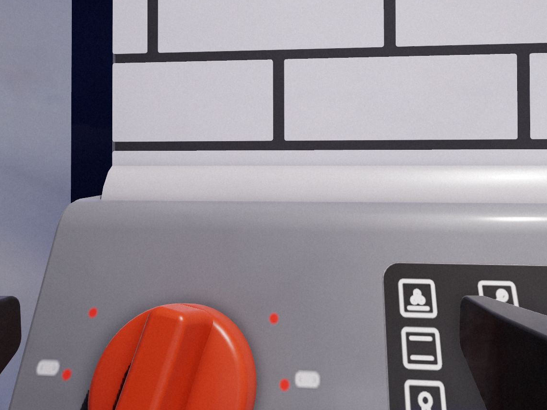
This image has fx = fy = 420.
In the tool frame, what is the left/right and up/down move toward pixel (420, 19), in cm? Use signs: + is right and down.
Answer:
[5.1, -7.4]
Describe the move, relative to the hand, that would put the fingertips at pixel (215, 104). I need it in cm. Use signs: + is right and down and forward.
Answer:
[-1.7, -4.6, 6.3]
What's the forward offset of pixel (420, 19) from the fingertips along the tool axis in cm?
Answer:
5.9
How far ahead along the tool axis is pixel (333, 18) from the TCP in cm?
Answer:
6.2
